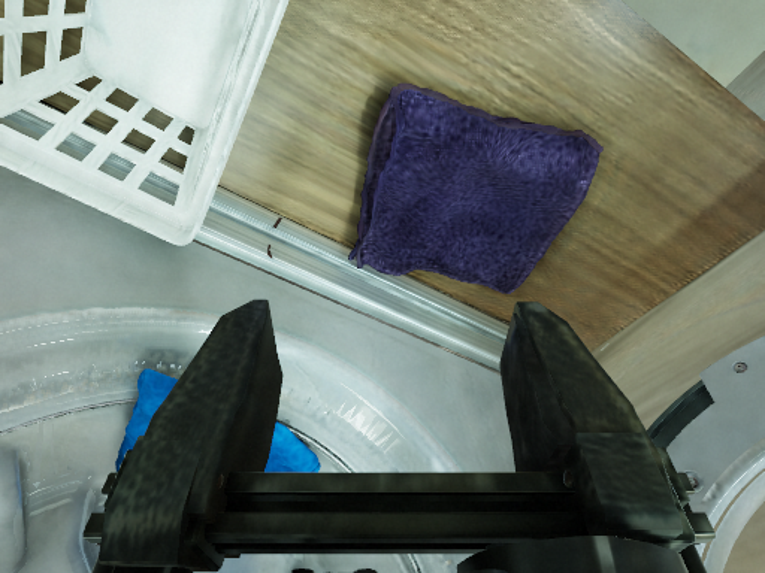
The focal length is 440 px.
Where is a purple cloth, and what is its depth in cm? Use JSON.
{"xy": [453, 212], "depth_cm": 24.2}
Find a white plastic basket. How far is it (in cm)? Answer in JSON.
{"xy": [199, 79], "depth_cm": 21.1}
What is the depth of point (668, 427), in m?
0.189
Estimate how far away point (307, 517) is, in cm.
7.0
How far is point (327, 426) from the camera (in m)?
0.228
